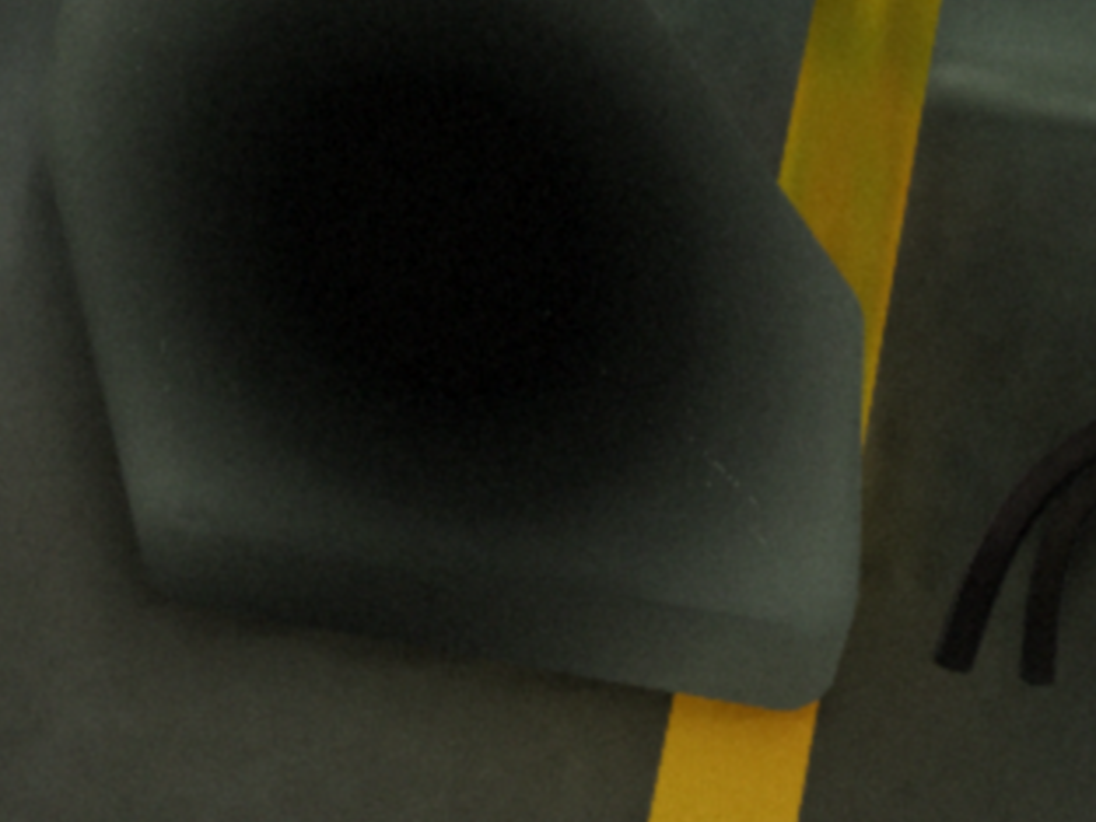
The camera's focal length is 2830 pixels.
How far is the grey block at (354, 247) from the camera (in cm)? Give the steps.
Physical size ≈ 22.8 cm
Edge pixels: (56, 194), (864, 338)
Size in the image = √((864 - 56)² + (338 - 194)²) = 821 px
Distance from the camera = focal length · physical size / size in the image = 2830 · 22.8 / 821 = 78.6 cm
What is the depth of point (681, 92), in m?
0.806
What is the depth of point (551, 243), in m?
0.782
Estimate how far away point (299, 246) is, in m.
0.782
